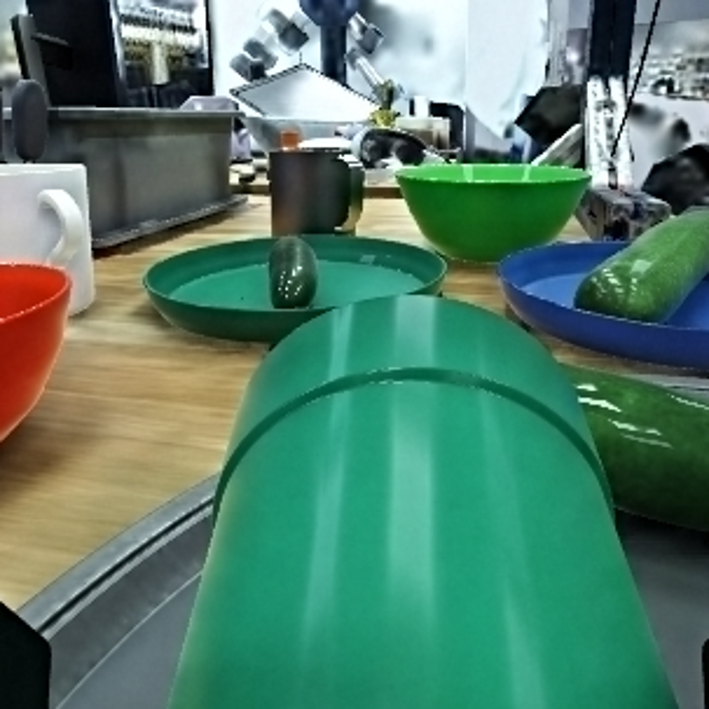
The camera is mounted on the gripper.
true distance the long green vegetable seen at 637,274 to the bright green bowl seen at 445,214 (centimetres) = 17.5
depth at the long green vegetable seen at 637,274 (centimetres) = 26.5
nearest pick (the bright green bowl seen at 445,214, the spot at 689,529) = spot at 689,529
depth of the spot at 188,260 (centimetres) = 40.4
distance from the spot at 689,529 to the spot at 188,260 (centimetres) = 33.7
estimated depth of the spot at 436,200 (centimetres) = 40.9
3D dist the spot at 113,50 to the spot at 249,356 (centimetres) = 127.3
